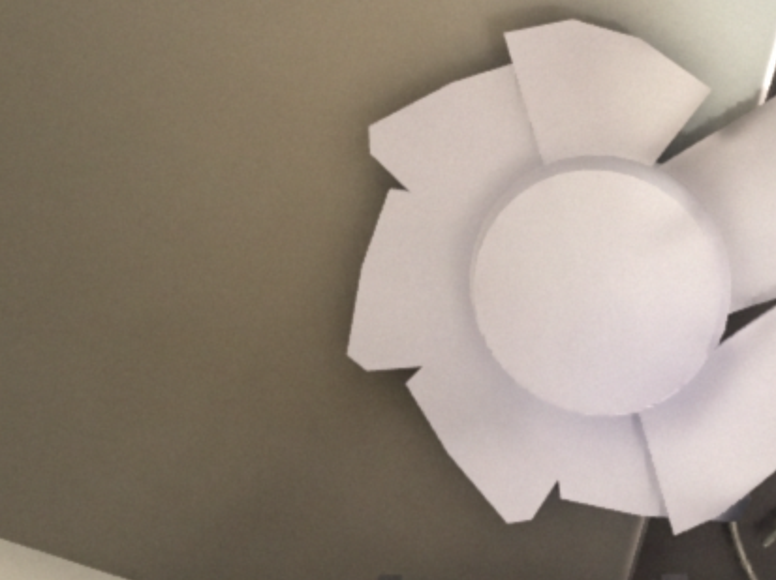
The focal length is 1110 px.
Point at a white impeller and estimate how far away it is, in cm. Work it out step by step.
Position in the image: (585, 235)
Edges: (610, 508), (653, 47)
Size in pixels = √((653 − 610)² + (508 − 47)²) = 463 px
Physical size ≈ 8.6 cm
Distance from the camera = focal length × physical size ÷ size in pixels = 1110 × 8.6 ÷ 463 = 20.6 cm
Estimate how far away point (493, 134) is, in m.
0.197
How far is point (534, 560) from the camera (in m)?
0.218
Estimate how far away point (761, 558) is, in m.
0.230
